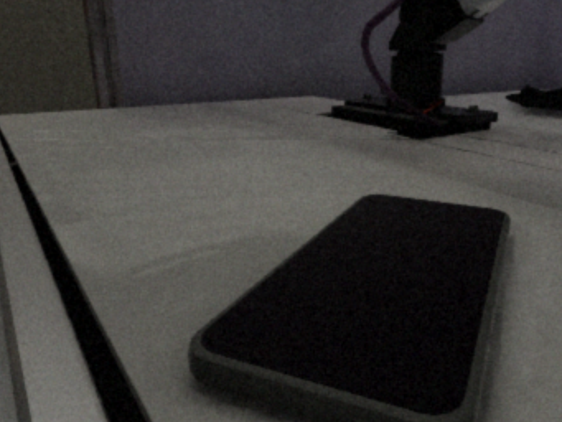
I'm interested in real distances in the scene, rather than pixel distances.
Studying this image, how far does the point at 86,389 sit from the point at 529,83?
1.323 meters

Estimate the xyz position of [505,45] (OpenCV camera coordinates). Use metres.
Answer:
(0.544, -0.402, 1.086)

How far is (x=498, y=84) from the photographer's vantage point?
3.644 feet

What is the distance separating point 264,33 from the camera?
76.4cm

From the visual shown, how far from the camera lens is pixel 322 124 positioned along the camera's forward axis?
0.532m

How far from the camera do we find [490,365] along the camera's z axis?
0.413 ft

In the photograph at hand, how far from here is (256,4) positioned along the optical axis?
74.4 cm

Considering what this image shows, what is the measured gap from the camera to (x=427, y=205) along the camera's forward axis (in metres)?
0.225

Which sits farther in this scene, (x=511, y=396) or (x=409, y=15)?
(x=409, y=15)

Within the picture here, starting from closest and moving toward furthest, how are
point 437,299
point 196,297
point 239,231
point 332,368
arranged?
point 332,368 → point 437,299 → point 196,297 → point 239,231

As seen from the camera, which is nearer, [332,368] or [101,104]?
[332,368]

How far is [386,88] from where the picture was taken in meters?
0.444

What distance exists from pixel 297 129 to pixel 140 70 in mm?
302

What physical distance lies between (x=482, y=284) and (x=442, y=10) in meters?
0.424

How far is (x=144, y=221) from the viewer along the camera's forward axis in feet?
0.799

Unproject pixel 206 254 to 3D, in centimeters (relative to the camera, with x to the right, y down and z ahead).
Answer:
(-3.0, 1.8, 20.3)

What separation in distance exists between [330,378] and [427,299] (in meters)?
0.047

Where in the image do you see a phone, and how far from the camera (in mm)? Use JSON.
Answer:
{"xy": [383, 304], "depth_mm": 140}
